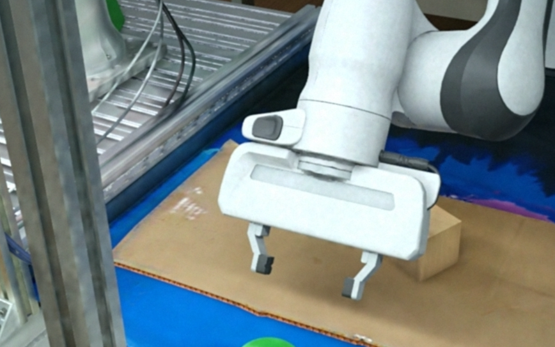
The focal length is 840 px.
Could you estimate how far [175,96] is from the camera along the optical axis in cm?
129.5

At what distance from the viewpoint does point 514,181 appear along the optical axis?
114.1cm

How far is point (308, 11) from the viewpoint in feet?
4.982

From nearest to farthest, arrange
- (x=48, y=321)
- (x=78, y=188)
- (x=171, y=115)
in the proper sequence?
(x=78, y=188)
(x=48, y=321)
(x=171, y=115)

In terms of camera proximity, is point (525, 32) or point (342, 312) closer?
point (525, 32)

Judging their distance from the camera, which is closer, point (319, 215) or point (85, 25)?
point (319, 215)

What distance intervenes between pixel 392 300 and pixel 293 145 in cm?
26.0

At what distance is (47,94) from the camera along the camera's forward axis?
1.164 ft

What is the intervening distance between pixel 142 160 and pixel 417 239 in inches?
19.92

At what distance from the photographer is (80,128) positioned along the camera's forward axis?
378 millimetres

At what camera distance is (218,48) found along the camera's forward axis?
143.8cm

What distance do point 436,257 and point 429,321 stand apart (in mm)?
82

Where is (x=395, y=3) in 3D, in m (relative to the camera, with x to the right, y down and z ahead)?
(0.106, -0.152, 0.759)

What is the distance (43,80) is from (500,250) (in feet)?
2.481

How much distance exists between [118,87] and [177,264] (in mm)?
427

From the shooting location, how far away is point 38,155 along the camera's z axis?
38.7 cm

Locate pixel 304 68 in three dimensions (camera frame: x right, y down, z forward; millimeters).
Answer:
(46, -183, 1468)

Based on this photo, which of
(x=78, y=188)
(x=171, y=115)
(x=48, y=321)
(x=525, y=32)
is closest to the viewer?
(x=78, y=188)

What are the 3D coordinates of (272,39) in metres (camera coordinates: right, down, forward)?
(-0.008, -0.226, 1.427)

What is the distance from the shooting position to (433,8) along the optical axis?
185.4cm

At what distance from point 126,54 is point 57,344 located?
0.955 meters

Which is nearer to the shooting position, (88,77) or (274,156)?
(274,156)

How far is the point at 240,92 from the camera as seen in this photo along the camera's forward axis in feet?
4.324
